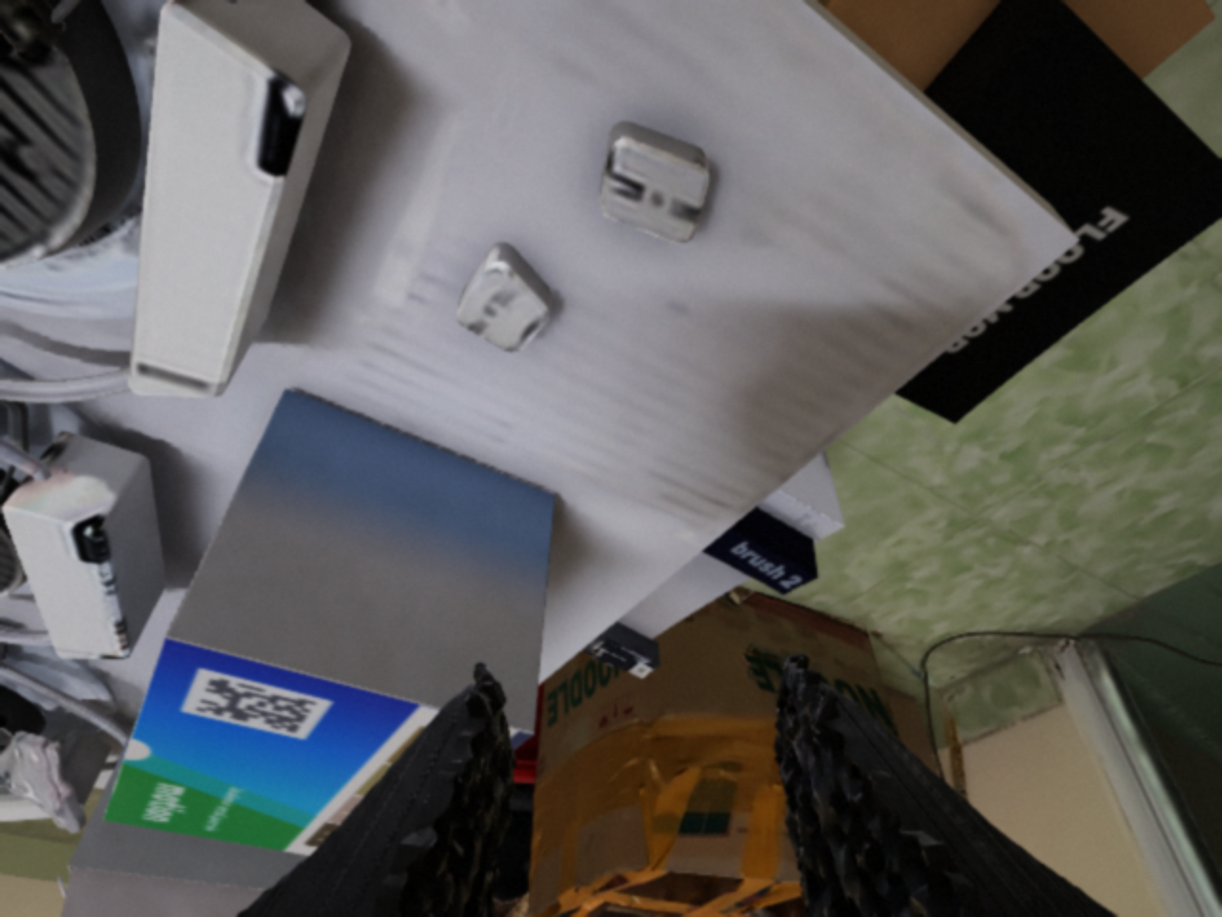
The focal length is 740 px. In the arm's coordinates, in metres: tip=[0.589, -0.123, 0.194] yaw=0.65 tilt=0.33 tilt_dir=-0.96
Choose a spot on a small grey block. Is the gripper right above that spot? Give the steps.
Small grey block: at (667, 195)
Where the gripper would land: (636, 262)
Offset right in the image ≈ 0.005 m
Offset up in the image ≈ 0.020 m
Image right, in the arm's axes = (cos(yaw), sin(yaw)) = (cos(0.65), sin(0.65)) = (0.796, 0.605)
Image up, in the arm's axes = (-sin(yaw), cos(yaw)) = (-0.605, 0.796)
Move = offset right · image right + offset up · image up = 0.005 · (0.796, 0.605) + 0.020 · (-0.605, 0.796) = (-0.008, 0.019) m
New position = tip + move = (0.589, -0.123) + (-0.008, 0.019) = (0.581, -0.104) m
Distance to move = √((-0.008)² + 0.019²) = 0.021 m
Lined up (within 0.02 m)? 0.021 ≥ 0.02, so no
